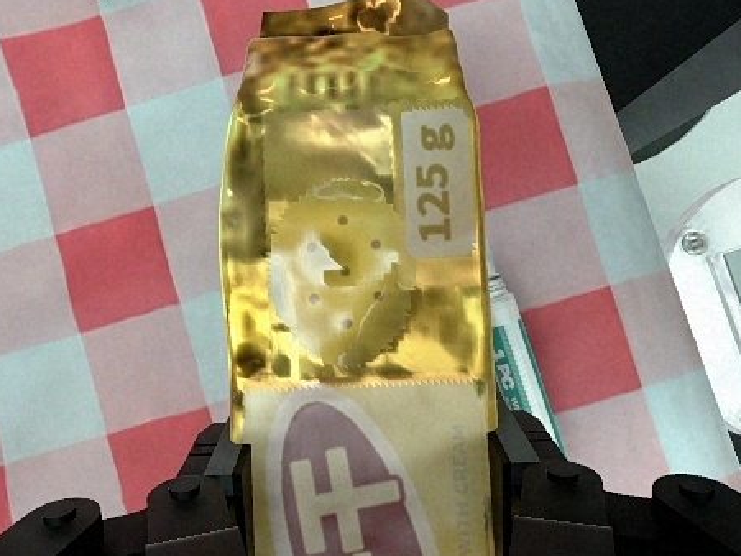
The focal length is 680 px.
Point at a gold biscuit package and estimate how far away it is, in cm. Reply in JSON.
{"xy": [377, 106], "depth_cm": 13.3}
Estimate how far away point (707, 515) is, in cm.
9.6
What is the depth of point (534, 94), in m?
0.265
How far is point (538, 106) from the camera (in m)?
0.264
